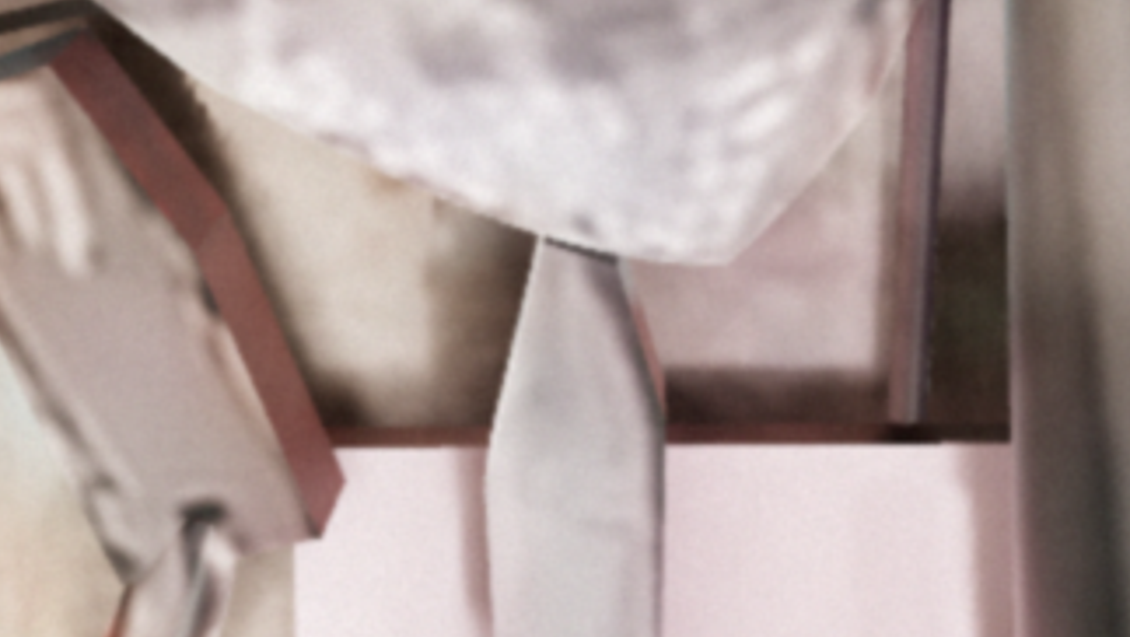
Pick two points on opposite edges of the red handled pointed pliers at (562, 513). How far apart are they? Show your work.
True size ~ 1.2 cm
Edge pixels: (487, 516), (664, 509)
Size in pixels = sqrt((664 - 487)**2 + (516 - 509)**2) = 177 px
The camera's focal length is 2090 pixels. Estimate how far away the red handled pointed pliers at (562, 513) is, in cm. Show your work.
Distance = focal length * true size / size in pixels = 2090 * 1.2 / 177 = 14.2 cm
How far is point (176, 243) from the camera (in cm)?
13.2
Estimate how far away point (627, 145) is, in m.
0.126
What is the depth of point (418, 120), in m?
0.126
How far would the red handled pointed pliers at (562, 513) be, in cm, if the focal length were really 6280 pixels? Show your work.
Distance = focal length * true size / size in pixels = 6280 * 1.2 / 177 = 42.6 cm
